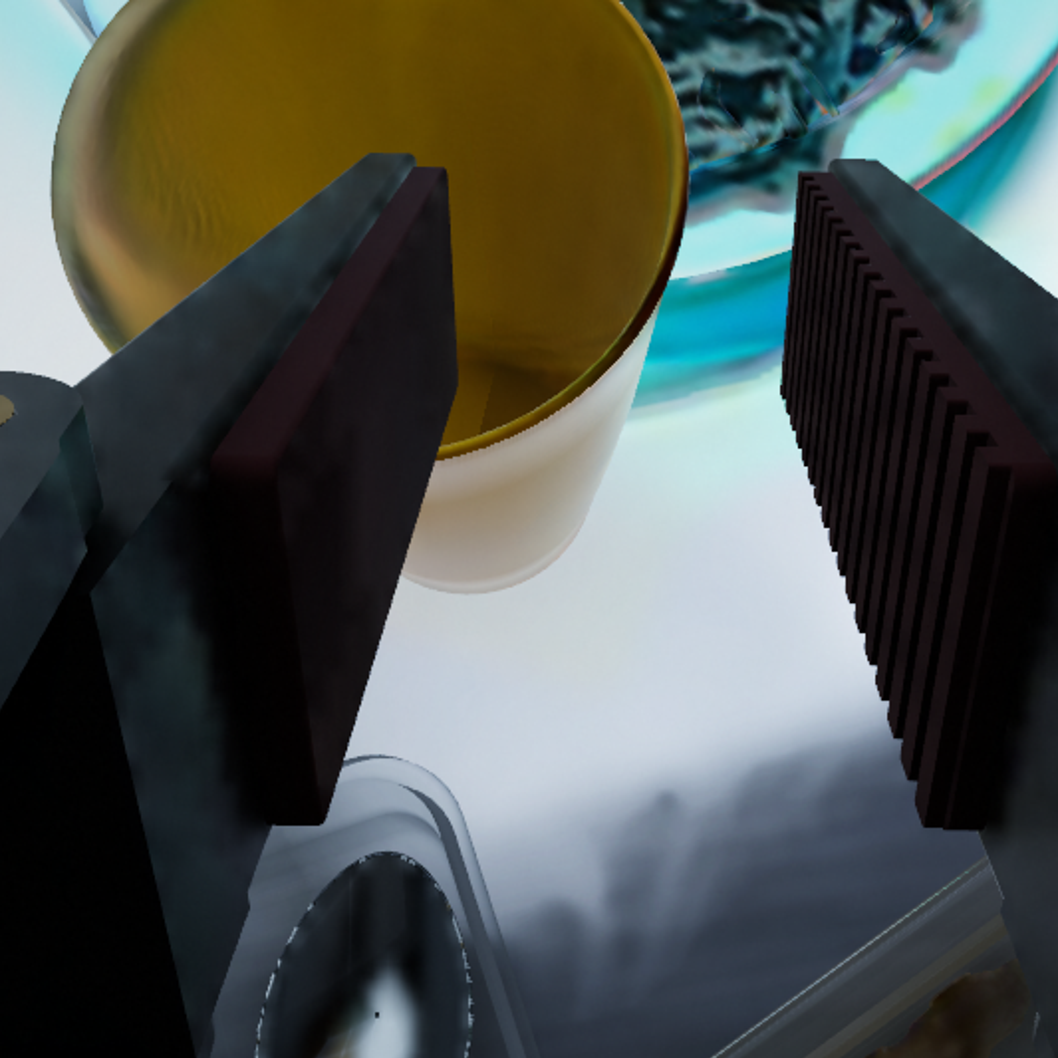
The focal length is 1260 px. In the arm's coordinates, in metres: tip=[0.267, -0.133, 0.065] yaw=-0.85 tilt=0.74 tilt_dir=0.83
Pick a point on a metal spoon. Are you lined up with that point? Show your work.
Metal spoon: at (384, 959)
Going straight down, the gripper lands at: (677, 608)
Offset right in the picture: about -0.057 m
Offset up in the picture: about -0.071 m
Picture right, in the arm's axes = (cos(yaw), sin(yaw)) = (cos(-0.85), sin(-0.85)) = (0.660, -0.751)
Picture up, in the arm's axes = (-sin(yaw), cos(yaw)) = (0.751, 0.660)
Move = offset right * picture right + offset up * picture up = -0.057 * (0.660, -0.751) + (-0.071) * (0.751, 0.660) = (-0.091, -0.004) m
Goal = tip + move = (0.267, -0.133) + (-0.091, -0.004) = (0.176, -0.137) m
Distance to move = sqrt((-0.091)^2 + (-0.004)^2) = 0.091 m
Lined up (within 0.02 m)? 0.091 >= 0.02, so no
